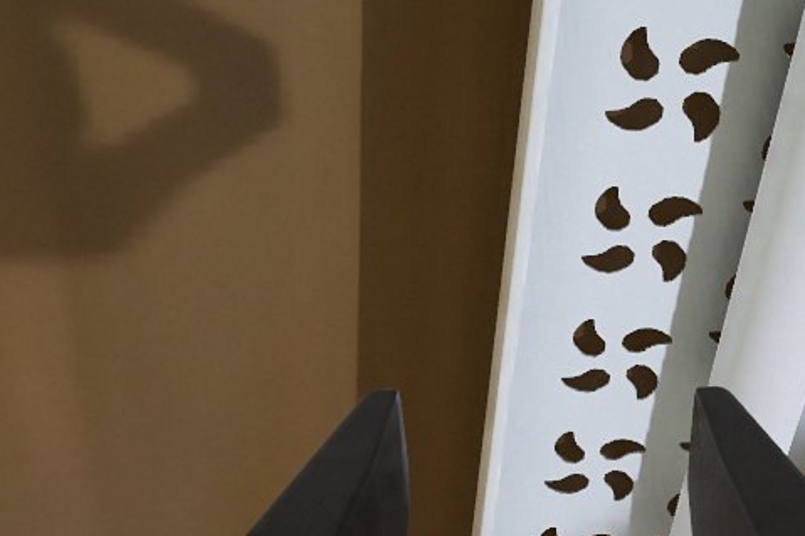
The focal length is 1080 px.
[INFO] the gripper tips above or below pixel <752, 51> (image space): below
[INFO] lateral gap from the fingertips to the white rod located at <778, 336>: right: 3.9 cm
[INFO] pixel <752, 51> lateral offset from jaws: right: 3.2 cm
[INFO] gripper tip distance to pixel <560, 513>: 12.6 cm
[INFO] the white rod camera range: 17.8 cm
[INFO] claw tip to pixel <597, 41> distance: 7.5 cm
